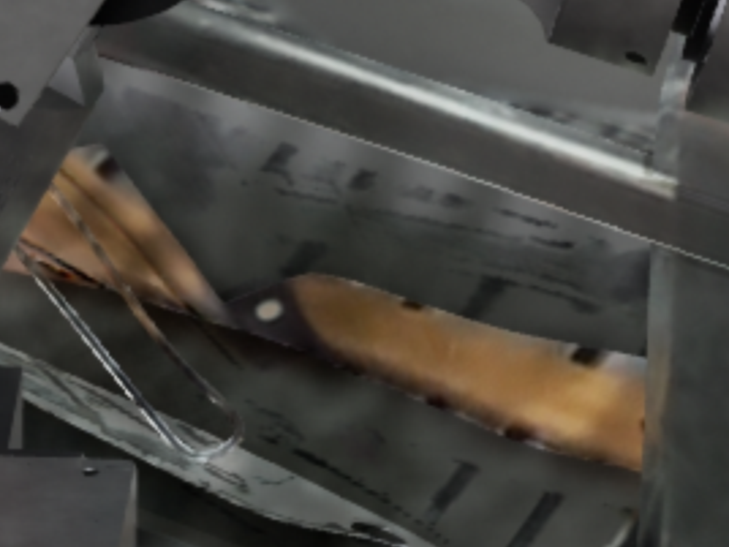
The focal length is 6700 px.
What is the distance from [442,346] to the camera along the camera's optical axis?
1756 millimetres

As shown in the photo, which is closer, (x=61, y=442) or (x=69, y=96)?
(x=69, y=96)

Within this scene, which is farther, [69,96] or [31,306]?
[31,306]

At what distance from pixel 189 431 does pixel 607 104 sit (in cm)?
21.5

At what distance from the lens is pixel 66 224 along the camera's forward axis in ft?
5.869

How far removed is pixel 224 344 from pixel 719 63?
630 mm

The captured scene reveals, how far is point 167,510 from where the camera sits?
5.633ft

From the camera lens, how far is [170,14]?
155.1 centimetres

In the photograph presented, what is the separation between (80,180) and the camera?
180.1 cm

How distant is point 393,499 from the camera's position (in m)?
1.721

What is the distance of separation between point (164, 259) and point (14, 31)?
2.184 feet

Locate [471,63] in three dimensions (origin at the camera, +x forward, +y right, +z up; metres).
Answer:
(1.568, 0.025, 0.049)

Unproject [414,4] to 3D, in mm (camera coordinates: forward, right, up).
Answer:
(1583, 12, 64)

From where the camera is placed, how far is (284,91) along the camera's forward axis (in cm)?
154.6

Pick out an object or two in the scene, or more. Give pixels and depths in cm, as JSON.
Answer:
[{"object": "metal utensil", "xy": [316, 510], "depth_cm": 170.9}, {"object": "wooden handled utensil", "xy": [501, 379], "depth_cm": 174.7}]

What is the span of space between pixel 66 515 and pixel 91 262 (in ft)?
0.977

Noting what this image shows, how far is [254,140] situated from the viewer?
1.818 m
